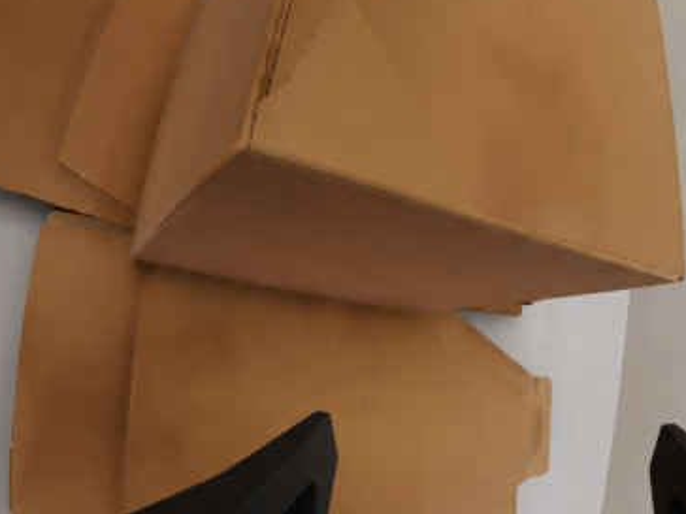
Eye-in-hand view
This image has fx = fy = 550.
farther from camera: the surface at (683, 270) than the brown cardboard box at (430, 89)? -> Yes
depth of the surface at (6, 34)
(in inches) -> Around 7.8in.
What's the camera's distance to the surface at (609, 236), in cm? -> The surface at (609, 236) sits about 14.0cm away.
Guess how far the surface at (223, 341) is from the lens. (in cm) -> About 24.4cm.
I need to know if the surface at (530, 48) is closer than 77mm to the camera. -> No
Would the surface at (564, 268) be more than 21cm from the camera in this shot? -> No
